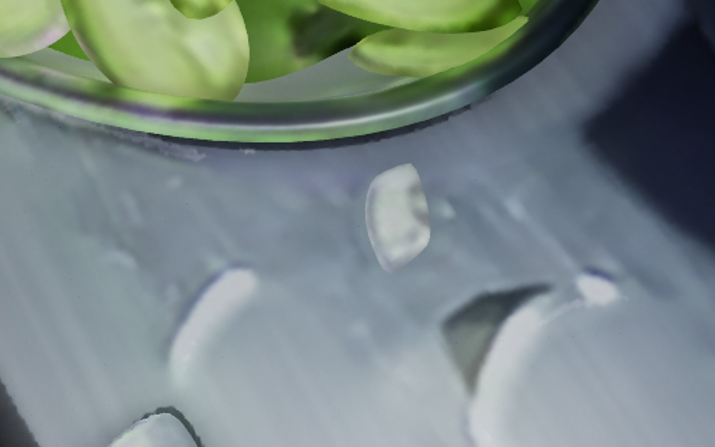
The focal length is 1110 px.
the onion crumb near (401,191) camera depth (m) = 0.182
estimated 3D distance, the onion crumb near (401,191) to point (396,99) (m) = 0.025
point (553,31) camera range (m) = 0.164
depth reading for point (114,24) (m) = 0.163
camera depth of point (291,59) (m) = 0.173
point (320,72) vs point (396,99) nearer = point (396,99)
viewer distance to point (570,14) (m) = 0.165
Euclidean distance point (114,24) to point (320,72) (m) = 0.041
